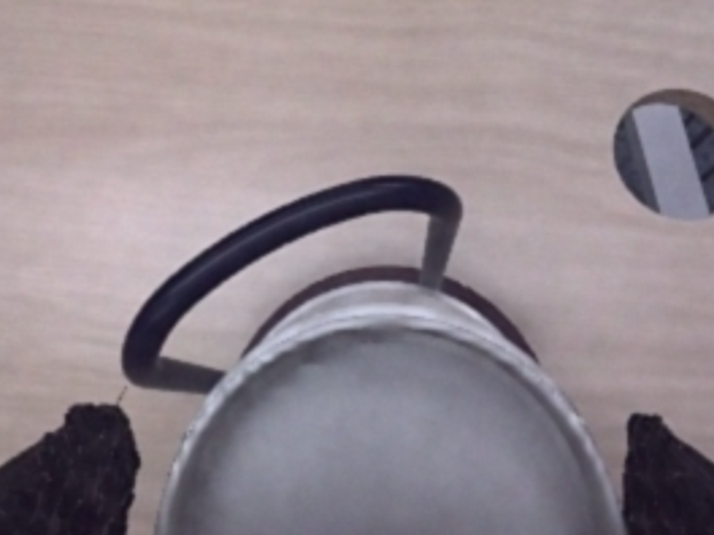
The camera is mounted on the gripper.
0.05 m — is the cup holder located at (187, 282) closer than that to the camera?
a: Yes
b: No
b
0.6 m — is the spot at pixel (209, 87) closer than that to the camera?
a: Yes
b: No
a
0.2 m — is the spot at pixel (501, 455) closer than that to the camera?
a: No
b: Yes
b
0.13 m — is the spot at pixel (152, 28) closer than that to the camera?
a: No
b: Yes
a
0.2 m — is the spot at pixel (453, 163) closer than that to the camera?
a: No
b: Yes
a
